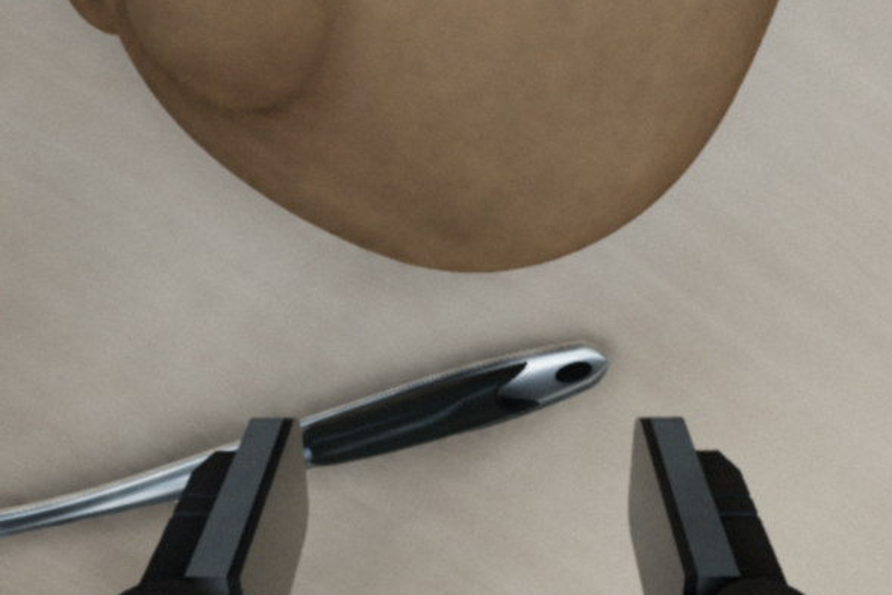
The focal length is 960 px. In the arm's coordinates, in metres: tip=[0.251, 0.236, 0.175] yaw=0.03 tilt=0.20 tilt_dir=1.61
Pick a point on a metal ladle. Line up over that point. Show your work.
Metal ladle: pixel (420, 423)
Where the gripper would land: (476, 269)
Error right in the image ≈ -0.016 m
Error up in the image ≈ -0.041 m
Image right, in the arm's axes = (cos(yaw), sin(yaw)) = (cos(0.03), sin(0.03)) = (1.000, 0.030)
Image up, in the arm's axes = (-sin(yaw), cos(yaw)) = (-0.030, 1.000)
Move = error right × image right + error up × image up = -0.016 × (1.000, 0.030) + (-0.041) × (-0.030, 1.000) = (-0.015, -0.041) m
Target = tip + move = (0.251, 0.236) + (-0.015, -0.041) = (0.236, 0.195) m
Length of the move = √((-0.015)² + (-0.041)²) = 0.044 m
Lined up to begin with (within 0.02 m)? 0.044 ≥ 0.02, so no
